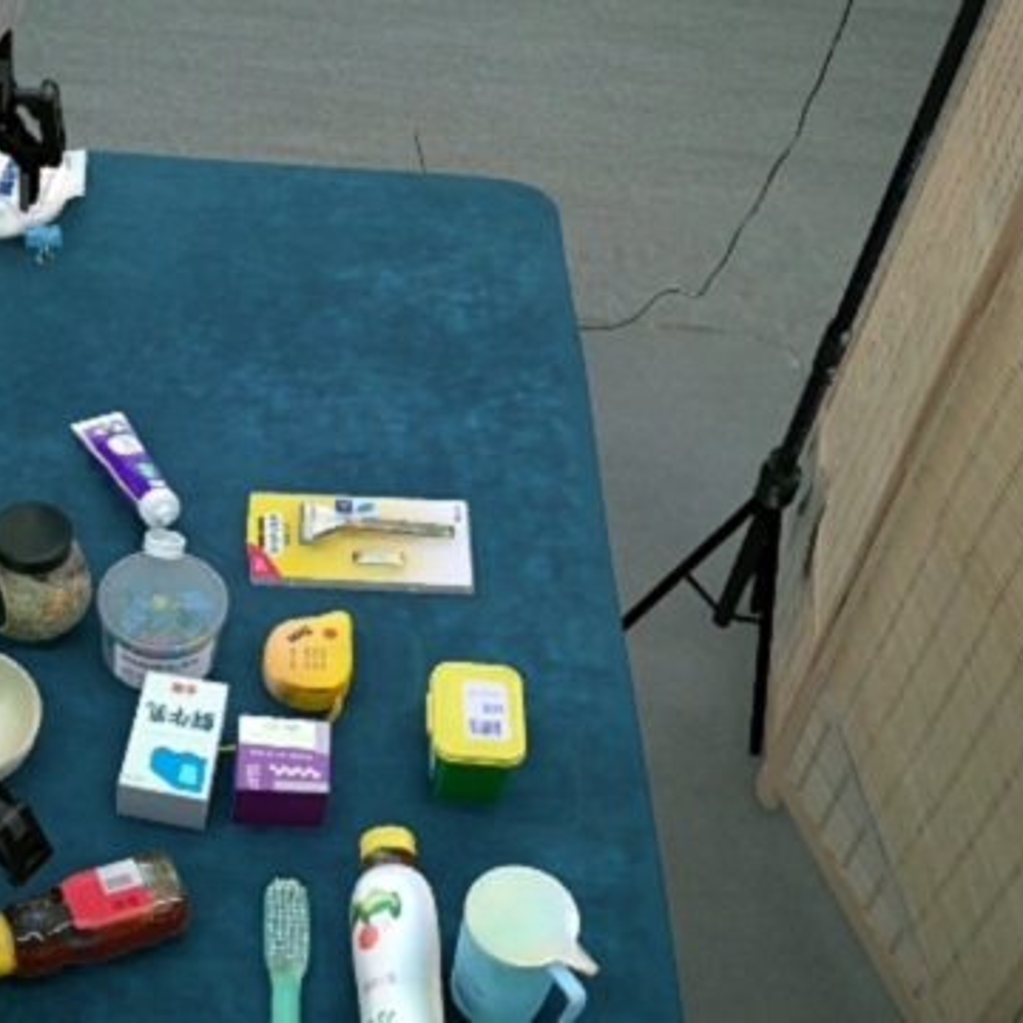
### Can you tell how far the honey bottle at (x=152, y=882) is from the camera? Use meters.
1.39 meters

### Which is nearer to us in this shot, the green brush or the black stand?
The green brush

### What is the length of the razor pack at its widest or tallest, whichever is longer? Use meters.
0.19 meters

### teleop here, will the honey bottle at (x=152, y=882) fit between the pads at 0.03 meters open? True or false?
False

